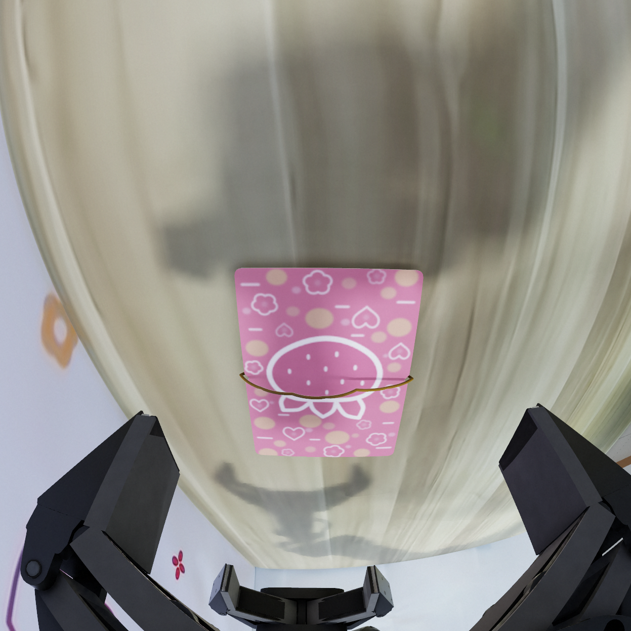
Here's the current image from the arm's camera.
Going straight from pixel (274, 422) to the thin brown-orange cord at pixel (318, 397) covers 48 mm.
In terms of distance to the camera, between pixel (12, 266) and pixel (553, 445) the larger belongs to pixel (12, 266).
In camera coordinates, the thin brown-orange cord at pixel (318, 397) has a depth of 180 mm.
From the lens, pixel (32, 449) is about 127 mm away.
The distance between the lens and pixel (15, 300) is 136 mm.
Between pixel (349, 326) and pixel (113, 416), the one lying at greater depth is pixel (113, 416).
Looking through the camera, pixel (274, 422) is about 210 mm away.
